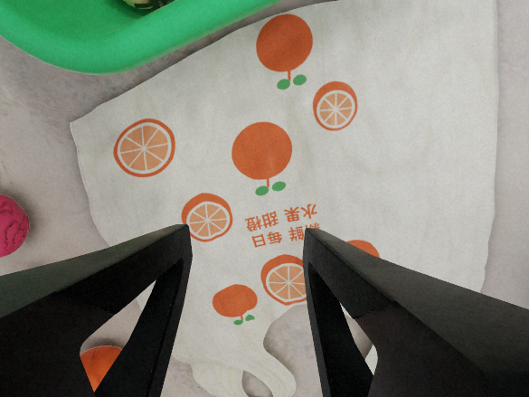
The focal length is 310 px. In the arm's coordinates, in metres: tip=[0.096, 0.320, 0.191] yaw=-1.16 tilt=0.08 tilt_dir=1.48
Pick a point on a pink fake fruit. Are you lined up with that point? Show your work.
Pink fake fruit: at (4, 222)
Going straight down, the gripper lands at: (268, 143)
Gap right in the image ≈ -0.226 m
Gap up in the image ≈ -0.068 m
Image right, in the arm's axes = (cos(yaw), sin(yaw)) = (cos(-1.16), sin(-1.16)) = (0.399, -0.917)
Image up, in the arm's axes = (-sin(yaw), cos(yaw)) = (0.917, 0.399)
Move = gap right × image right + gap up × image up = -0.226 × (0.399, -0.917) + (-0.068) × (0.917, 0.399) = (-0.153, 0.180) m
Goal = tip + move = (0.096, 0.320) + (-0.153, 0.180) = (-0.057, 0.500) m
Length of the move = √((-0.153)² + 0.180²) = 0.236 m
Lined up (within 0.02 m)? 0.236 ≥ 0.02, so no
